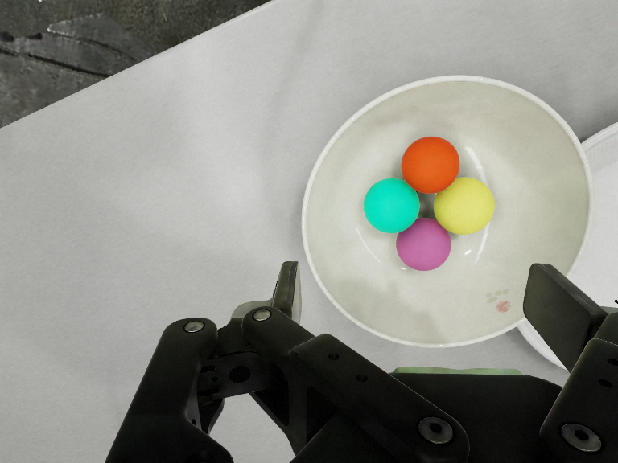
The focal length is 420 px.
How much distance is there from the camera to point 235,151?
1.069 feet

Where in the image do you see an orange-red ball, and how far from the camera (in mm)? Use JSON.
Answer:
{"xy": [429, 162], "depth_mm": 270}

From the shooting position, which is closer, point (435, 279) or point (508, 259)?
point (508, 259)

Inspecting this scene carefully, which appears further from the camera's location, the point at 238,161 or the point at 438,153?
the point at 238,161

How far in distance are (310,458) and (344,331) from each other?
0.30m

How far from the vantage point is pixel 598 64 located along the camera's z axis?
0.944ft

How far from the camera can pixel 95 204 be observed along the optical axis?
0.35 metres

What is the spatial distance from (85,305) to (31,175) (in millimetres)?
124

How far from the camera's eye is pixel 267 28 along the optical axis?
11.58 inches

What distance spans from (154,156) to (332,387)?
0.959 ft

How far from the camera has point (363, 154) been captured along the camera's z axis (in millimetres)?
299

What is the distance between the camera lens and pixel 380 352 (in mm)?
381

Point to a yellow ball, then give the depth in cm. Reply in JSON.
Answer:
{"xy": [450, 208], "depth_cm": 28.3}

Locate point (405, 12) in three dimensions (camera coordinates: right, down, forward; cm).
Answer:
(6.6, -15.0, 28.5)

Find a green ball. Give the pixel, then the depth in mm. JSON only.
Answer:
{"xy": [401, 201], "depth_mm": 281}

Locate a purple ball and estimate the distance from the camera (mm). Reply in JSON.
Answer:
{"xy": [426, 248], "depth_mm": 289}

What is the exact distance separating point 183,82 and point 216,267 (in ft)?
0.50

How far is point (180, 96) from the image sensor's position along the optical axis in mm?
314

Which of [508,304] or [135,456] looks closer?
[135,456]

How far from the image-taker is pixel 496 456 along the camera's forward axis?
7.6cm

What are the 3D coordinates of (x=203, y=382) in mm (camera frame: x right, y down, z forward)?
(-28, 41, 112)
